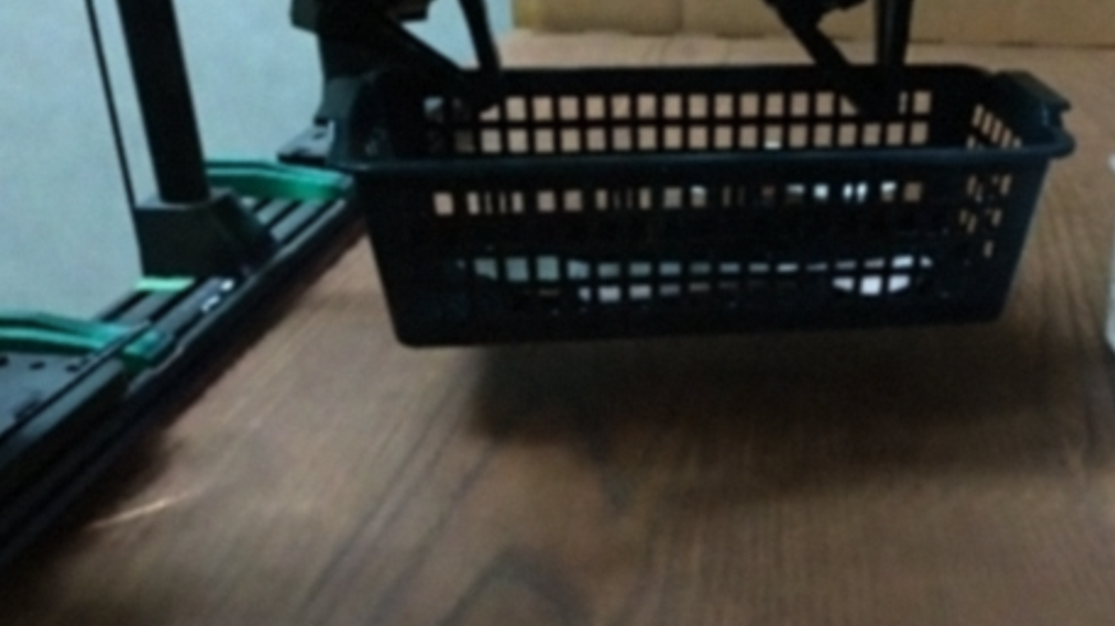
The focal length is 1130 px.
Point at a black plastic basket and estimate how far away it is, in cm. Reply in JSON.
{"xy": [409, 257], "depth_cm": 43.8}
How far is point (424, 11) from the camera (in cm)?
78.7
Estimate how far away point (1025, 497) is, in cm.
44.3
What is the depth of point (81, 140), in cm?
143.4
